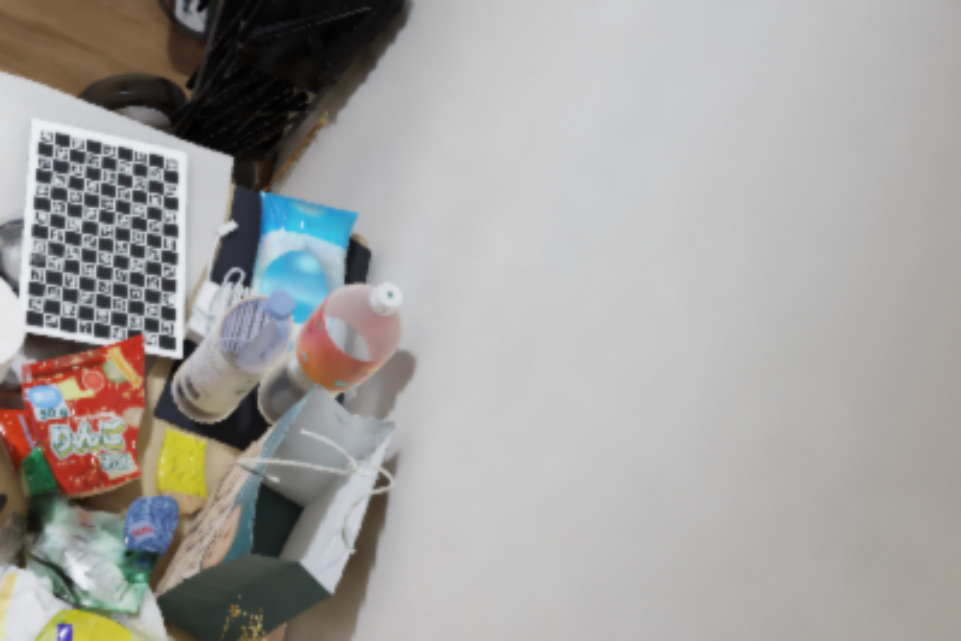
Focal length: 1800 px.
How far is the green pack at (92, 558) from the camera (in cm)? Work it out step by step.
Actual size ≈ 14.6 cm
Edge pixels: (24, 536), (150, 578)
Apparent size = √((150 − 24)² + (578 − 536)²) = 133 px
Depth = focal length × actual size / apparent size = 1800 × 14.6 / 133 = 197.6 cm
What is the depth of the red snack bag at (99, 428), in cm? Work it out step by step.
Actual size ≈ 15.9 cm
Edge pixels: (79, 352), (116, 486)
Apparent size = √((116 − 79)² + (486 − 352)²) = 139 px
Depth = focal length × actual size / apparent size = 1800 × 15.9 / 139 = 205.9 cm
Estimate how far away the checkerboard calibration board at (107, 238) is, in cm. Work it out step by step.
Actual size ≈ 19.9 cm
Edge pixels: (24, 232), (185, 244)
Apparent size = √((185 − 24)² + (244 − 232)²) = 161 px
Depth = focal length × actual size / apparent size = 1800 × 19.9 / 161 = 222.5 cm
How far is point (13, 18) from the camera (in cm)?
315.8
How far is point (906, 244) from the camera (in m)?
1.138
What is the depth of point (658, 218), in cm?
151.7
